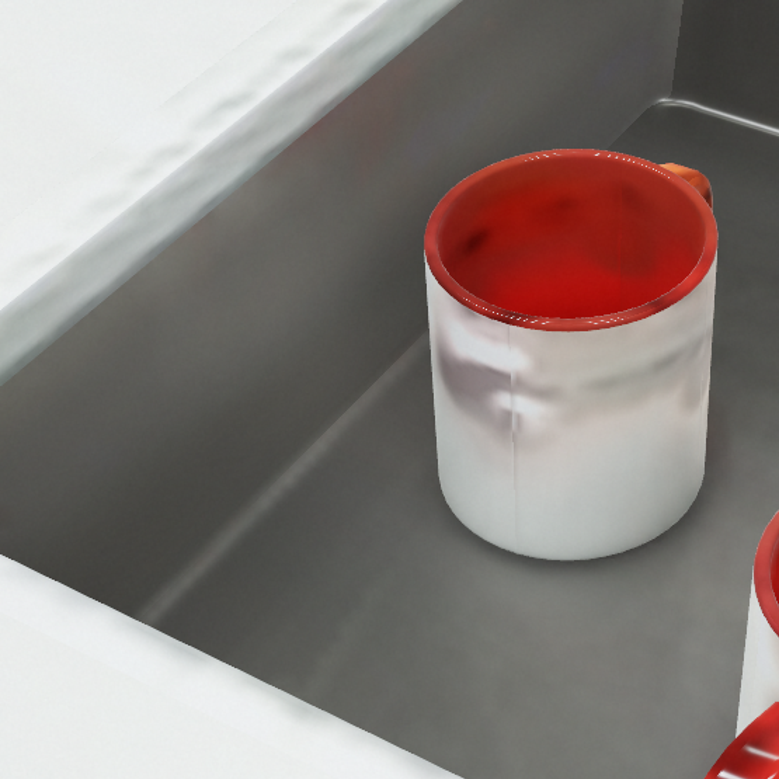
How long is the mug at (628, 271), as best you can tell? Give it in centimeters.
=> 12.4cm
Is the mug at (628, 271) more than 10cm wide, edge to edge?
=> no
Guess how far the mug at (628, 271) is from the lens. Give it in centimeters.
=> 63.1cm
